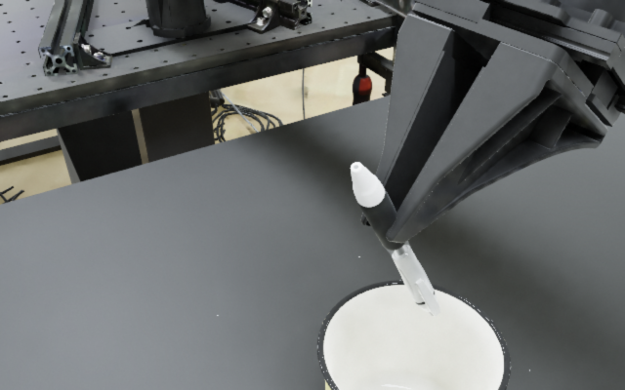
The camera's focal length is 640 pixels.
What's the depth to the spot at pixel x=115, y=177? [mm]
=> 595
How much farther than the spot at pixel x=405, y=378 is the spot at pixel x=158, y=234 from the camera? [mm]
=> 131
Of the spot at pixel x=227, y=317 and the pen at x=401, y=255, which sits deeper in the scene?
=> spot at pixel x=227, y=317
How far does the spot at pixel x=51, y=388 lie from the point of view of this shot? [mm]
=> 412
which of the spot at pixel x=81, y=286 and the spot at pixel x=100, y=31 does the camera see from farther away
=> spot at pixel x=100, y=31
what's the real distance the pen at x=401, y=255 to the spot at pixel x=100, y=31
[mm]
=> 543
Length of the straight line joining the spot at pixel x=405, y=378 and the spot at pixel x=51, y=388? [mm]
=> 226
